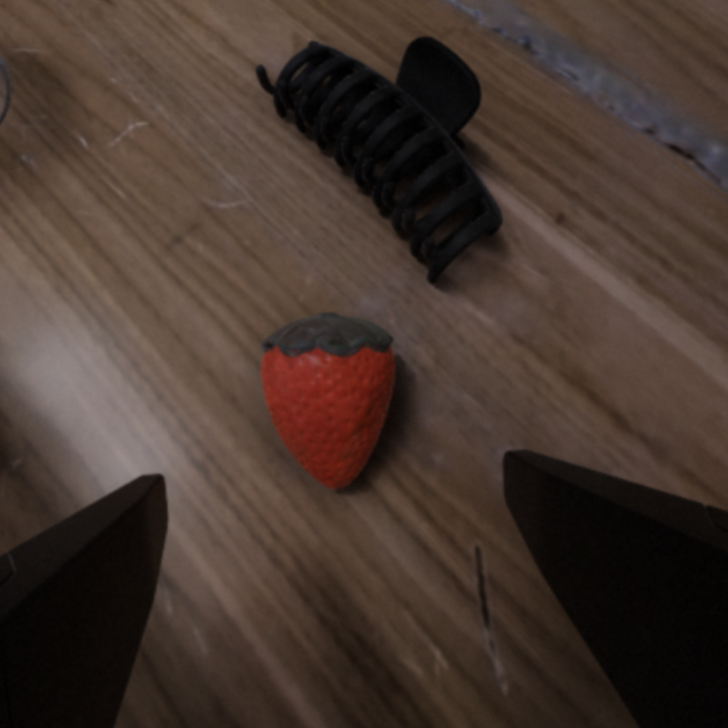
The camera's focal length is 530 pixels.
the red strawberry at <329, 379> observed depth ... 15.4 centimetres.
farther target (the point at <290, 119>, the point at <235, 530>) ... The point at <290, 119>.
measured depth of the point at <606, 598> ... 8.7 centimetres.
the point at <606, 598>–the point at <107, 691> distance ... 7.0 centimetres.
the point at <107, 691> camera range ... 7.5 centimetres.
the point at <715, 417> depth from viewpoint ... 21.0 centimetres.
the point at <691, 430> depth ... 20.7 centimetres.
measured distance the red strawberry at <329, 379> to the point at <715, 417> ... 14.1 centimetres.
